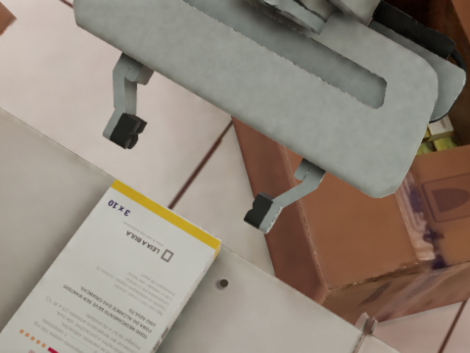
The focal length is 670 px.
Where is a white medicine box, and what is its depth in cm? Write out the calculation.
Pixel: (114, 290)
Opposite edges: (55, 259), (162, 340)
Apparent size = sqrt((162 - 55)^2 + (340 - 259)^2) = 134 px
Physical size ≈ 7.2 cm
Depth = focal length * physical size / apparent size = 670 * 7.2 / 134 = 36.0 cm
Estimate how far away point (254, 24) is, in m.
0.349
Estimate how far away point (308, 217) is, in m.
0.757
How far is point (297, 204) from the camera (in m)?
0.773
